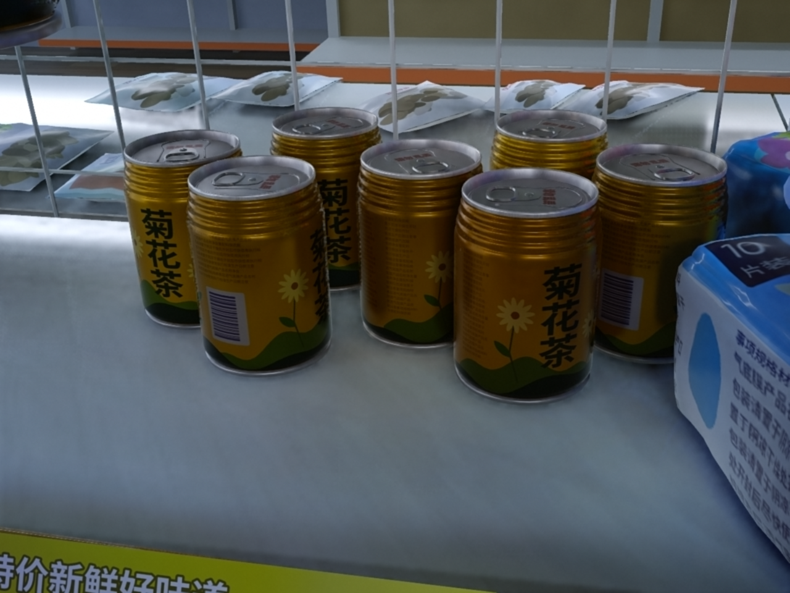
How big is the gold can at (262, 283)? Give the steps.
Real span ~ 10.8 cm
Opposite edges: (248, 155), (273, 376)
Span in the image = sqrt((273 - 248)**2 + (376 - 155)**2) = 222 px
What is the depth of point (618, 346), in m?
0.423
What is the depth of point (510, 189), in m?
0.390
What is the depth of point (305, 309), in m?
0.414
